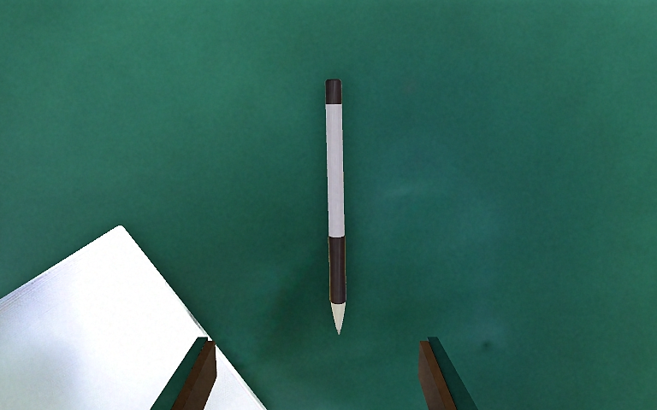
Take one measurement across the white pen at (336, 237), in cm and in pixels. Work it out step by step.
True size: about 13.7 cm
Endpoints: (333, 79), (339, 334)
Size in the image = sqrt((339 - 333)^2 + (334 - 79)^2) = 255 px
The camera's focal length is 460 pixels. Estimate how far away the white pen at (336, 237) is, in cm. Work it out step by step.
Distance from the camera = focal length * true size / size in the image = 460 * 13.7 / 255 = 24.7 cm
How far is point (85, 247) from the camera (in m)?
0.24
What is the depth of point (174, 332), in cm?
25.5
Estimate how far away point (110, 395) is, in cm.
26.4
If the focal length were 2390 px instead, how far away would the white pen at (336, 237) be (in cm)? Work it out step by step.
Distance from the camera = focal length * true size / size in the image = 2390 * 13.7 / 255 = 128.4 cm
